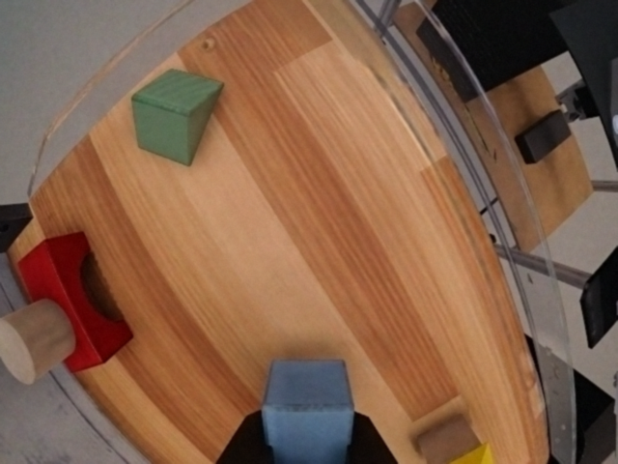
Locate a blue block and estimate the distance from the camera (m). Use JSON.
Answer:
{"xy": [308, 411], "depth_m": 0.079}

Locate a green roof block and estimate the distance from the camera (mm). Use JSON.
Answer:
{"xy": [157, 108], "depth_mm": 99}

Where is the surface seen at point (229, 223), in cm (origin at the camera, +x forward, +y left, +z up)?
(12.5, 3.3, 0.3)

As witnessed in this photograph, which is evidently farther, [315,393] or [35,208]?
[35,208]

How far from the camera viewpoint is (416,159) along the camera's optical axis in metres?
0.12

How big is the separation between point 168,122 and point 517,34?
1.281ft

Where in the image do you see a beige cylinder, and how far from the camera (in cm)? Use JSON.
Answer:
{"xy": [42, 323], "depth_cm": 8.4}

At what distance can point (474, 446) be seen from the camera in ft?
0.37

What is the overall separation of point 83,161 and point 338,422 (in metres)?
0.16

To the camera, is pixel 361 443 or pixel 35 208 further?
pixel 35 208

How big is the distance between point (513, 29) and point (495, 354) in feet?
1.19

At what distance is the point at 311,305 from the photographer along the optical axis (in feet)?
0.42

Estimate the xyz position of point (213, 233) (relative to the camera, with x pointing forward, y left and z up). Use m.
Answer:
(0.125, 0.040, -0.001)

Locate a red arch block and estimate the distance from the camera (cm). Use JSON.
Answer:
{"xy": [43, 273], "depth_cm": 9.7}

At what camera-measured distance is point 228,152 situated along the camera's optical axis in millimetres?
121

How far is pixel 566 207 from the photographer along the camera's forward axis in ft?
1.60

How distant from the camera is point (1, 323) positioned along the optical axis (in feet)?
0.23

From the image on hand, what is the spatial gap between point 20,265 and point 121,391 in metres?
0.09

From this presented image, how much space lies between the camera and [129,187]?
0.12 meters

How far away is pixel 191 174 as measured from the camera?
122 mm

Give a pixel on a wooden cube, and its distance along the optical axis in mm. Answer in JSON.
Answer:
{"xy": [453, 440], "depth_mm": 123}

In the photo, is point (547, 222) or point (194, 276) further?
point (547, 222)
